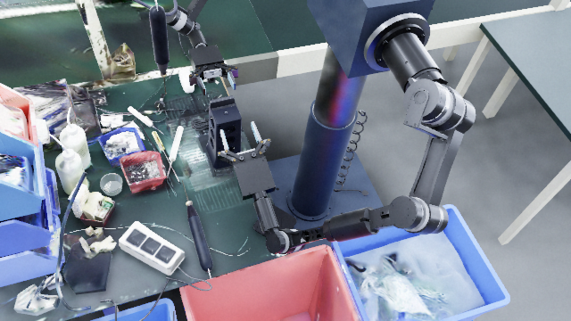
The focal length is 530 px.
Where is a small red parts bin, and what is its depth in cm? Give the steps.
Pixel: (149, 156)
Edge pixels: (137, 151), (149, 188)
Size in pixels = sqrt((149 - 137)**2 + (188 - 151)**2) = 39 px
True size ~ 12.1 cm
Depth = focal length * true size / size in pixels = 530 * 12.1 / 39 = 164.4 cm
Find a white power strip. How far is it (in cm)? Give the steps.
Pixel: (153, 244)
Edge pixels: (125, 232), (177, 266)
Size in pixels = sqrt((177 - 125)**2 + (266 - 232)**2) = 62 px
True size ~ 17.2 cm
Depth = focal length * true size / size in pixels = 530 * 17.2 / 62 = 147.0 cm
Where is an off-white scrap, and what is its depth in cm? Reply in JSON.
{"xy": [107, 243], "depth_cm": 146.3}
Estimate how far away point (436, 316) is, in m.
1.649
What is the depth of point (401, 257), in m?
1.726
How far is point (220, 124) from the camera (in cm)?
151.9
